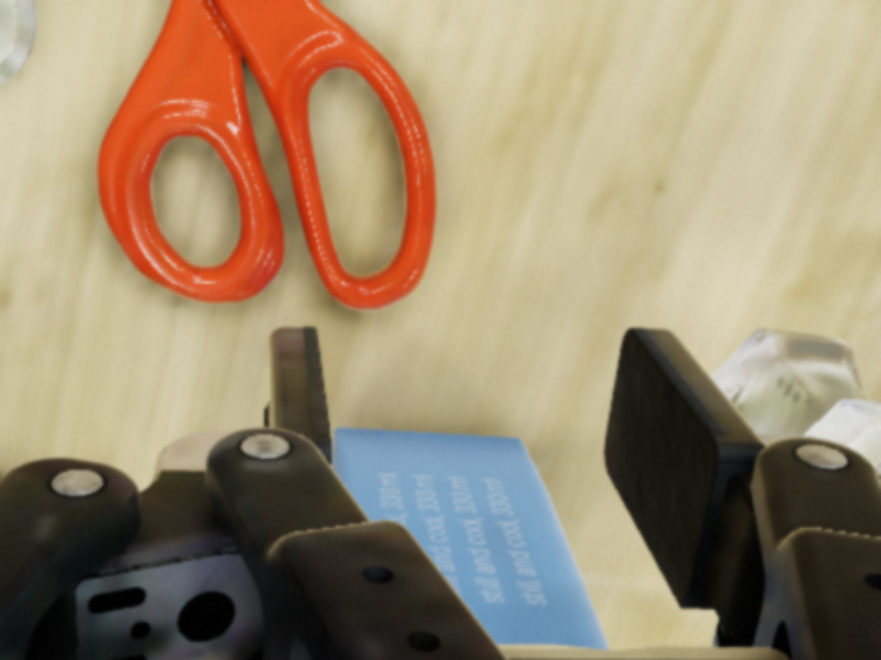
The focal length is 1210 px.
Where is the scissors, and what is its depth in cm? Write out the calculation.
Pixel: (176, 79)
Edges: (100, 144), (433, 160)
Apparent span = sqrt((433 - 100)^2 + (160 - 144)^2) = 333 px
Actual span: about 7.6 cm
Depth = focal length * actual span / apparent span = 1210 * 7.6 / 333 = 27.6 cm
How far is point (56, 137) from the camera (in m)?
0.285
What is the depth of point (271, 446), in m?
0.121
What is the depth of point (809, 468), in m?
0.122
